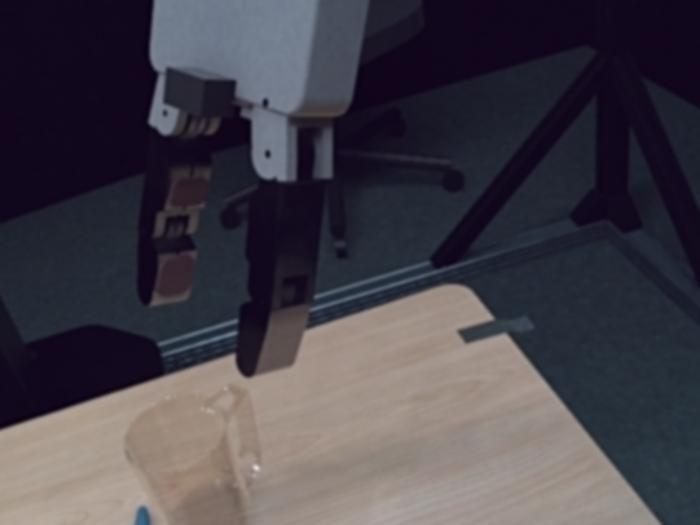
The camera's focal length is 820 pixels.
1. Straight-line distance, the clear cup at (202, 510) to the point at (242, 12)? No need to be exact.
1 ft.
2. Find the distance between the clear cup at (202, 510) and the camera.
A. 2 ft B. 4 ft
A.
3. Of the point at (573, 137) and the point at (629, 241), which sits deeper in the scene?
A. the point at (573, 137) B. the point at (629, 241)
A.
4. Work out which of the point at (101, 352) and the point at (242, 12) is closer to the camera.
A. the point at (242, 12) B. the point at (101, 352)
A.
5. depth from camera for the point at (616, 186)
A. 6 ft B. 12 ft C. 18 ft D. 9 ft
A.
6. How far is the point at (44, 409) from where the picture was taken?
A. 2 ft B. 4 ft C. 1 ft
B.
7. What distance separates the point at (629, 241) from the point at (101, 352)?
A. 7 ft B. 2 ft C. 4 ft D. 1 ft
C.
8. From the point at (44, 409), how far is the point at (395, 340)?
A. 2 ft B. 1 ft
A.
